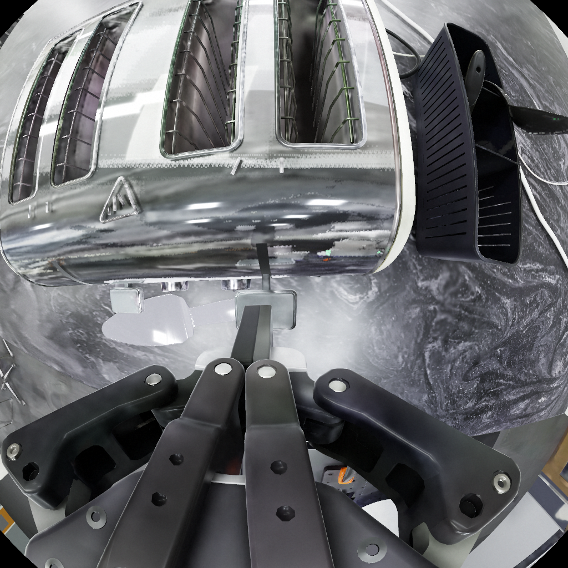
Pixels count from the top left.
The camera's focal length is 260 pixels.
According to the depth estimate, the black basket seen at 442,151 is 0.196 metres from the camera.
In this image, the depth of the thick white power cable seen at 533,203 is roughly 0.248 metres.
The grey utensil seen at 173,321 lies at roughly 0.272 metres from the camera.
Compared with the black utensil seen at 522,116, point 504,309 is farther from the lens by 0.163 metres.
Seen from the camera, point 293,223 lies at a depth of 0.100 metres.
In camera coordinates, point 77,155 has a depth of 0.109 metres.
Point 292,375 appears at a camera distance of 0.072 metres.
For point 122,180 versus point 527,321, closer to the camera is point 122,180.
